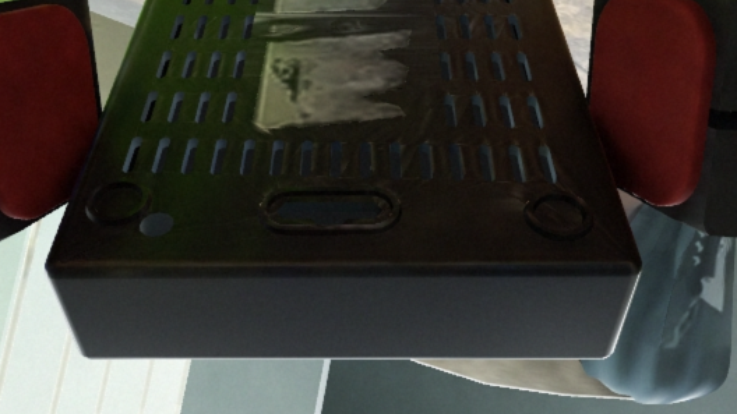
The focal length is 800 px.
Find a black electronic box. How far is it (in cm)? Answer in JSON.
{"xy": [374, 106], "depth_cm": 15.2}
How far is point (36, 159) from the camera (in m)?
0.14
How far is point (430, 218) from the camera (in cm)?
13.0
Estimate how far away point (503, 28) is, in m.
0.17
